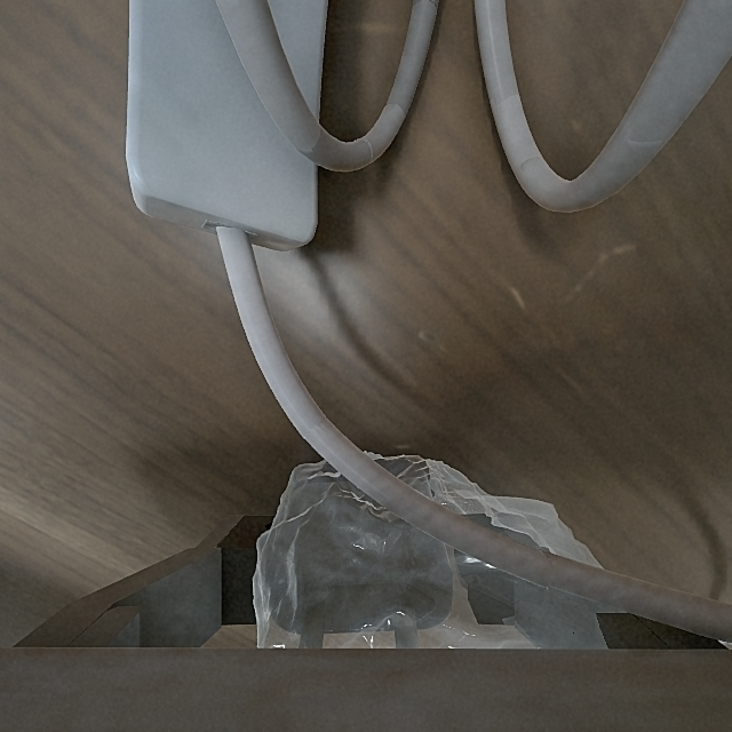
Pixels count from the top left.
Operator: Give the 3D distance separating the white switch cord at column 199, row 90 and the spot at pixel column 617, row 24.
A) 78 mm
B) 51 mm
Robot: A
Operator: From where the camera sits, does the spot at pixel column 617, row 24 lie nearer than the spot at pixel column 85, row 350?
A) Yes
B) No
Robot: A
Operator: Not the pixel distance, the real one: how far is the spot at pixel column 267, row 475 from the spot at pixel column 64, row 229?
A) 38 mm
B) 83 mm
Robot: B
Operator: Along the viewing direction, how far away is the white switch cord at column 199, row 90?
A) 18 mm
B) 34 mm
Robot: B
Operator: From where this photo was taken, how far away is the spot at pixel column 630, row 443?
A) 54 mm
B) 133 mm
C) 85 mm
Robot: C
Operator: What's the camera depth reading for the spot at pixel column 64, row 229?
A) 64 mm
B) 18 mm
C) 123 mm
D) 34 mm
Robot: A
